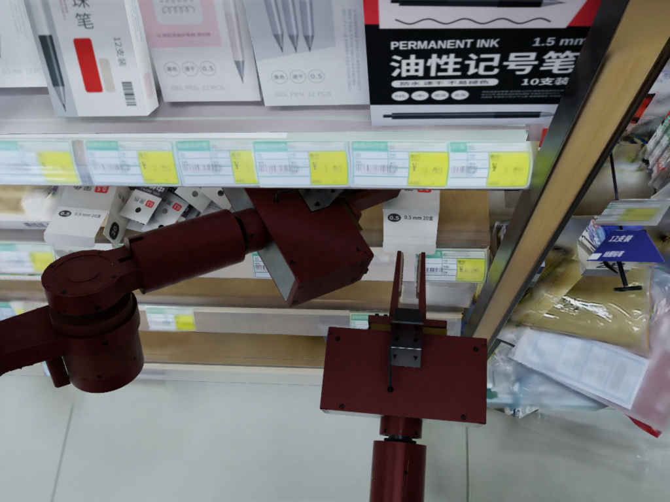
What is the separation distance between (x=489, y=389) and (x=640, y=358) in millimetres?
248

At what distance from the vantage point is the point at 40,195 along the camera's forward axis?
66.9 cm

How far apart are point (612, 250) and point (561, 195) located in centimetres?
40.5

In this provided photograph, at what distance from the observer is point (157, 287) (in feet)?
1.544

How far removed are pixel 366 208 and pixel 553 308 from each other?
1.878ft

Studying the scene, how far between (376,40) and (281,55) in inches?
3.14

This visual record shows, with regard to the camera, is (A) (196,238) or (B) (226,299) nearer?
(A) (196,238)

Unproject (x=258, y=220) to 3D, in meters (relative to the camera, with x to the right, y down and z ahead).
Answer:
(-0.063, -0.025, 0.505)

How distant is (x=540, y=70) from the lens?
0.380 metres

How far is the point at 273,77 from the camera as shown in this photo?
428mm

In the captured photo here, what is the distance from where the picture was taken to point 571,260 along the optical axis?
108.0cm

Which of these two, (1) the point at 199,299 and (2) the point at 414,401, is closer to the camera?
(2) the point at 414,401

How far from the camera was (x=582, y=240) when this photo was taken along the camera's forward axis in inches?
33.77

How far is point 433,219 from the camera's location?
59.7cm

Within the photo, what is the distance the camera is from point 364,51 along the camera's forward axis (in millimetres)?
406

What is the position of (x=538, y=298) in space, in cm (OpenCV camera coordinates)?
(35.4, 8.2, 106.3)

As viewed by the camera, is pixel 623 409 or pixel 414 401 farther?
pixel 623 409
